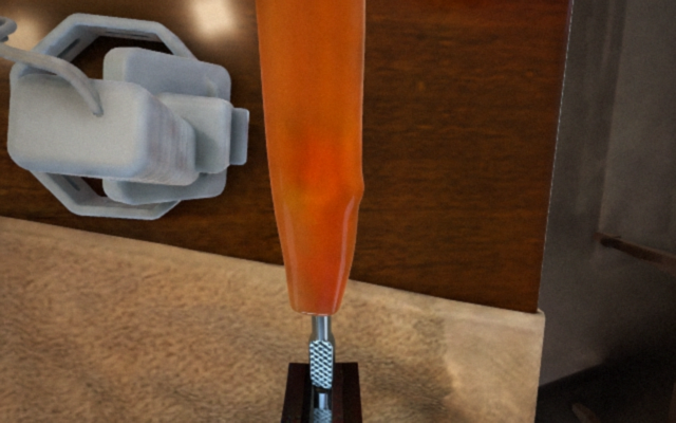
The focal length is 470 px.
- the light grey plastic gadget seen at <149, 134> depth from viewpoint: 5 inches
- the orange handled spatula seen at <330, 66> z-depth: 3 inches
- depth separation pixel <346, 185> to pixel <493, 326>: 8 inches
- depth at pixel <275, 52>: 3 inches
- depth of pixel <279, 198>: 4 inches
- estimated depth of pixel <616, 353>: 48 inches
